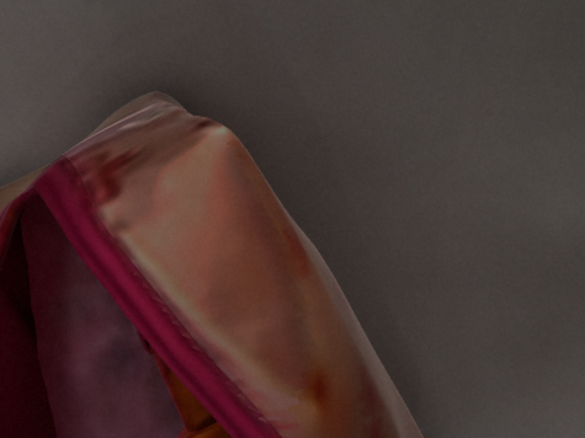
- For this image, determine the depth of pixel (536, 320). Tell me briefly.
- The distance between the lens and pixel (536, 320) is 0.257 meters.
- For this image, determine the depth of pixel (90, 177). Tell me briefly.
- The distance between the lens and pixel (90, 177) is 0.170 meters.
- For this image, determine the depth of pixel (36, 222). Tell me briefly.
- The distance between the lens and pixel (36, 222) is 0.228 meters.
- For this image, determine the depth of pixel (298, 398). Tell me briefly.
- The distance between the lens and pixel (298, 398) is 0.163 meters.
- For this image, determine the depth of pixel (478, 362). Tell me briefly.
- The distance between the lens and pixel (478, 362) is 0.261 meters.
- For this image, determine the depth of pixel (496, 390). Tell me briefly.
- The distance between the lens and pixel (496, 390) is 0.265 meters.
